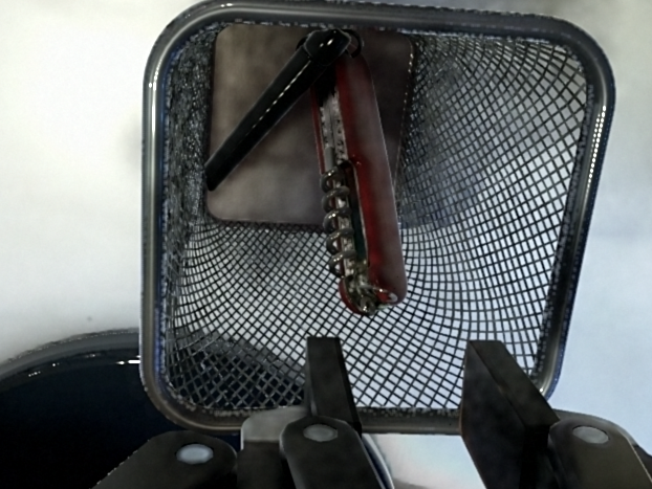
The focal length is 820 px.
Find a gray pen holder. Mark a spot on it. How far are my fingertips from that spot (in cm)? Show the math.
Where the fingertips would meet: pixel (400, 384), depth ≈ 16.9 cm
Gray pen holder: pixel (251, 27), depth ≈ 26.4 cm
Forward = object depth - fingertip depth = 26.4 - 16.9 = 9.5 cm
Right of the fingertips ≈ -3.5 cm
Down from the fingertips ≈ -9.7 cm
Total distance = √(forward² + right² + down²) = √(9.5² + (-3.5)² + (-9.7)²) = 14.0 cm
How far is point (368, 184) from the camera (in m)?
0.233
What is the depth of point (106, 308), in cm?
29.5
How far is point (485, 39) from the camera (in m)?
0.203
